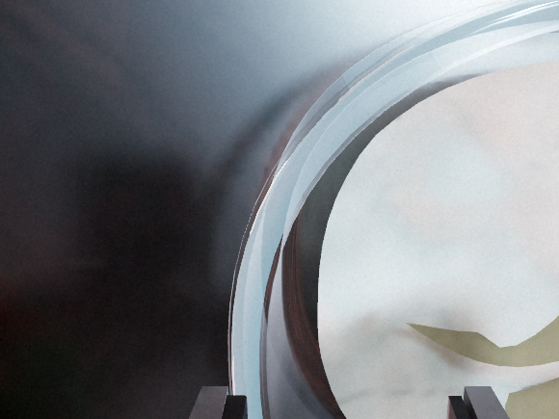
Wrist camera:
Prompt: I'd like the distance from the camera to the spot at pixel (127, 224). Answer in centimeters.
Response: ~17.2 cm.

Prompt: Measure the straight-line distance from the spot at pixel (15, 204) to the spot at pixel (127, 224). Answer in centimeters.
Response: ~2.8 cm.

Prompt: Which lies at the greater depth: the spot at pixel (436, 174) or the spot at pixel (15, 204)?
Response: The spot at pixel (15, 204).

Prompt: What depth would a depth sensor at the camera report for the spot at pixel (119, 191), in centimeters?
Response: ~16.9 cm.

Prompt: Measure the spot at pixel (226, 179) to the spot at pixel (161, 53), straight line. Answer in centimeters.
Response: ~3.4 cm.

